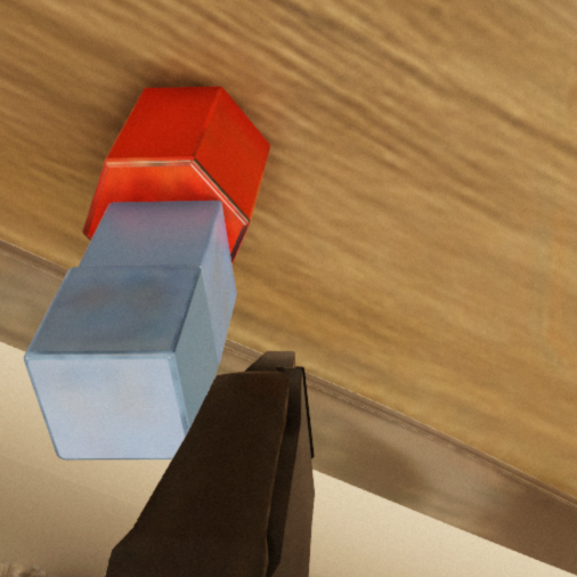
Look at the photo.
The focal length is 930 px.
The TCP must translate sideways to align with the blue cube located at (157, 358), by 60 mm to the left.
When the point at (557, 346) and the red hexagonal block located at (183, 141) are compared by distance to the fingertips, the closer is the red hexagonal block located at (183, 141).
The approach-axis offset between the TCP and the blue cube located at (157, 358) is 40 mm.
